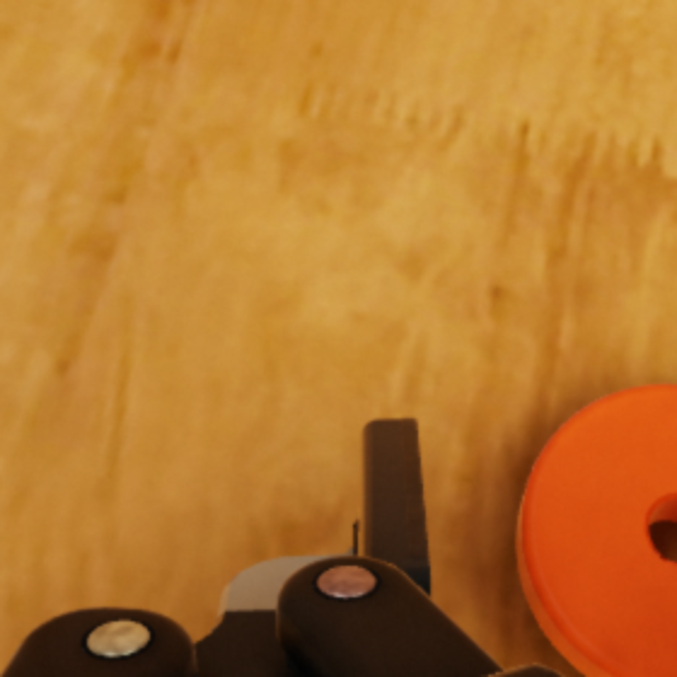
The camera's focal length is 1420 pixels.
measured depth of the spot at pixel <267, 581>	13.4 centimetres
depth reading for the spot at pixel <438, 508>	17.8 centimetres
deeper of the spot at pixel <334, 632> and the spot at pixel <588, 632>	The spot at pixel <588, 632>
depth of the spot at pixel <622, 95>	20.3 centimetres
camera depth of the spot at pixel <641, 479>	16.9 centimetres
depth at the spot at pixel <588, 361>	18.6 centimetres
